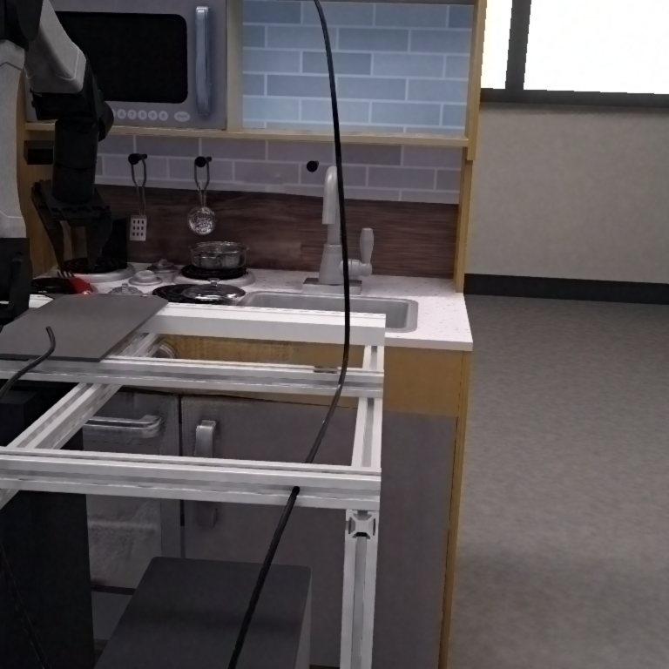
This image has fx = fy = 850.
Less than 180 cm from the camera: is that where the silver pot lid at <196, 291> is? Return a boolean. true
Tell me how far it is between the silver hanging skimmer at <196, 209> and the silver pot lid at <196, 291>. 26.2 cm
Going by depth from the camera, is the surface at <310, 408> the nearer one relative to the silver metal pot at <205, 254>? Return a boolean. true
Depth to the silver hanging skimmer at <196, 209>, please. 142.1 cm
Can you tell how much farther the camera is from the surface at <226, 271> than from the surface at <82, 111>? 27.3 cm
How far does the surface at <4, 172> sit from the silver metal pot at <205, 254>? 52.4 cm
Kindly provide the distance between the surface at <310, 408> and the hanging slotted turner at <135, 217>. 52.2 cm
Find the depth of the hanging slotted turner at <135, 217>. 144.8 cm
